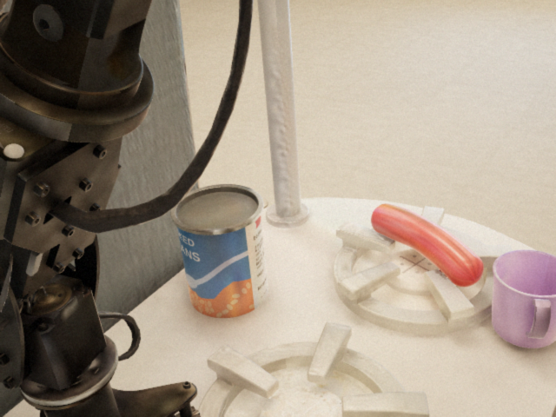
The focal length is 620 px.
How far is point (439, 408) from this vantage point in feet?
1.238

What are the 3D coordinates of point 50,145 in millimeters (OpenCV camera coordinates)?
(-58, -16, 159)

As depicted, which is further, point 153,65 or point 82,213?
point 153,65

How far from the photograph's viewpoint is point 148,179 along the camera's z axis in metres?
0.535

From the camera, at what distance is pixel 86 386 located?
9.53 inches

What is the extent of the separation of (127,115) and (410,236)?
0.338 m

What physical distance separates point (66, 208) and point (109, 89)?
0.133ft

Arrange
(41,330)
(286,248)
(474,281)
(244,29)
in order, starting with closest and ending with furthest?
(244,29) < (41,330) < (474,281) < (286,248)

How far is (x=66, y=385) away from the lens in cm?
23.6

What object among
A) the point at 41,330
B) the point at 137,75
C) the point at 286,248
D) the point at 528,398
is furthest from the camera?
the point at 286,248

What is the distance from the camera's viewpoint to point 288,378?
40.5 centimetres

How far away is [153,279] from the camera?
0.581 m

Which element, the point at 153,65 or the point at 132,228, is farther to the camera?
the point at 132,228

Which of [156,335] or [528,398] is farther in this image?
[156,335]

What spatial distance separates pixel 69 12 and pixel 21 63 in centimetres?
1.9

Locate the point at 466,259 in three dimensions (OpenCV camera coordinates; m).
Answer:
(0.132, 0.035, 0.433)

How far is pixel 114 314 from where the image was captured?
28.6cm

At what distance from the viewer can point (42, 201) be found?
16.8cm

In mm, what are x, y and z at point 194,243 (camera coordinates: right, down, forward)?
(-59, 25, 433)

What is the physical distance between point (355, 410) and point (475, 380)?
0.092 meters

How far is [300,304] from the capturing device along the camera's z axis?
470mm

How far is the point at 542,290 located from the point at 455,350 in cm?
7.8

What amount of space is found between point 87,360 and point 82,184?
0.093 meters
